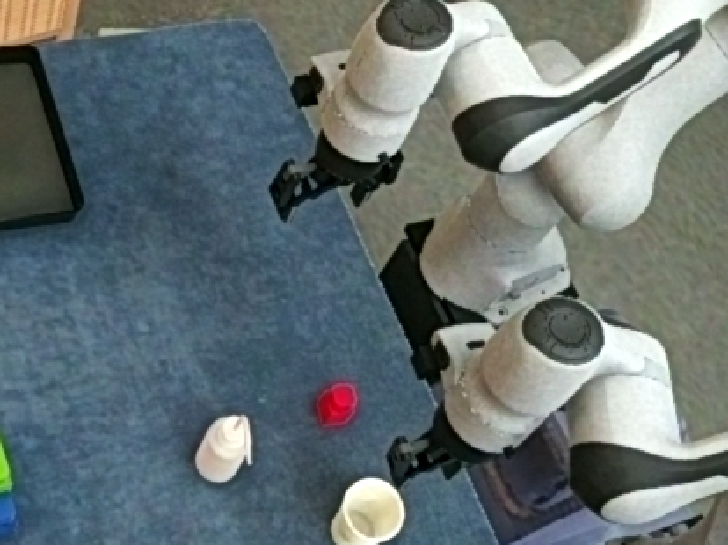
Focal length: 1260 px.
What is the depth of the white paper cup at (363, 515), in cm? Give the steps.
Real size: about 9.6 cm
Edge pixels: (332, 532), (399, 496)
Size in pixels = sqrt((399 - 332)^2 + (532 - 496)^2) = 76 px
Distance from the camera = focal length * real size / size in pixels = 1260 * 9.6 / 76 = 159.2 cm
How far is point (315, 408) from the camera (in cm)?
162.1
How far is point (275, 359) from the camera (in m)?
1.65
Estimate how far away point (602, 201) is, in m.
1.43
